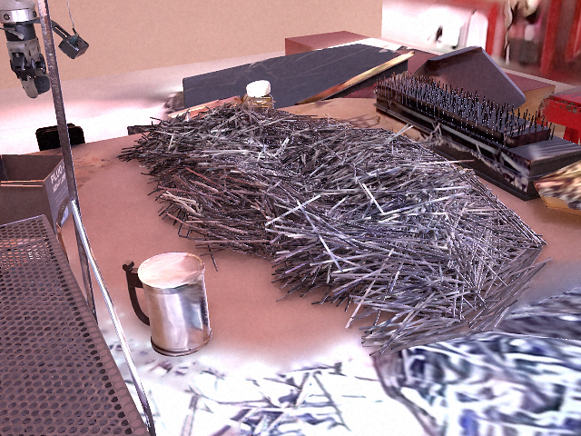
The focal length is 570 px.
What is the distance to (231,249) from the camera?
924mm

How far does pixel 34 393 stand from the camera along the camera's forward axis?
0.576 metres

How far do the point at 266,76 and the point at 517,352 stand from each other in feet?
6.333

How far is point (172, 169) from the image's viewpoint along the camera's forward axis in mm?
1128

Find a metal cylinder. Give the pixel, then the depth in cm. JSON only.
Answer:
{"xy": [182, 314], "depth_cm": 71.7}

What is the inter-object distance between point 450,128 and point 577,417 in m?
0.789

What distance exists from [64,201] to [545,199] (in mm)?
783

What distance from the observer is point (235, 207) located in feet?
3.309

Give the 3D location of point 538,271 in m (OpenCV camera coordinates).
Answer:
(0.386, 0.083, 0.880)

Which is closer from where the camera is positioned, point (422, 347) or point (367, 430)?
point (367, 430)

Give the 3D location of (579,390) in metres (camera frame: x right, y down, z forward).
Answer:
(0.323, 0.192, 0.632)

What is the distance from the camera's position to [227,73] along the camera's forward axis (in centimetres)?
249.2

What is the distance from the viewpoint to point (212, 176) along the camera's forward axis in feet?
3.437

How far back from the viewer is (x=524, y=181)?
109.8cm

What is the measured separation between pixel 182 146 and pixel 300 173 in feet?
0.856

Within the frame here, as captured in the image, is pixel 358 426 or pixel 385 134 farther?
pixel 385 134

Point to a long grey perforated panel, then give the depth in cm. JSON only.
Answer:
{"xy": [73, 381], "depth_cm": 59.0}

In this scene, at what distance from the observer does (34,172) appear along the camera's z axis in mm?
1118

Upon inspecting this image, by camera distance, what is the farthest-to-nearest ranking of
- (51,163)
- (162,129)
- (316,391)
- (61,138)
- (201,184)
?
(162,129), (51,163), (201,184), (316,391), (61,138)
